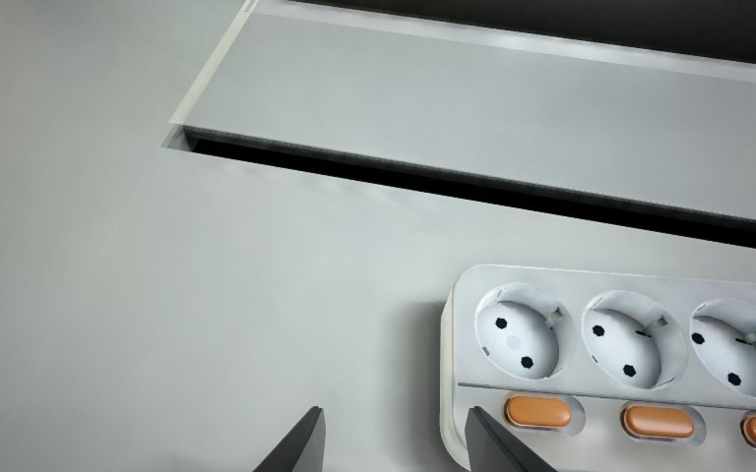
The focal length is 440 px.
Operator: With 30 cm more along my pointing direction, would I still be short of pixel [215, 183]?
Options: Yes | No
Robot: No
Operator: What distance along the pointing axis separates the jaws from the cable hatch lid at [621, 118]?
Options: 21.7 cm | 42.3 cm
Robot: 21.7 cm
Operator: Forward gap along the tool axis between gripper tips and pixel [604, 107]?
Options: 5.1 cm | 22.7 cm | 13.8 cm | 8.4 cm
Robot: 22.7 cm
Operator: How far to the side of the end effector does the cable hatch lid lie?
Options: 15.8 cm to the left | 15.8 cm to the right
Robot: 15.8 cm to the right
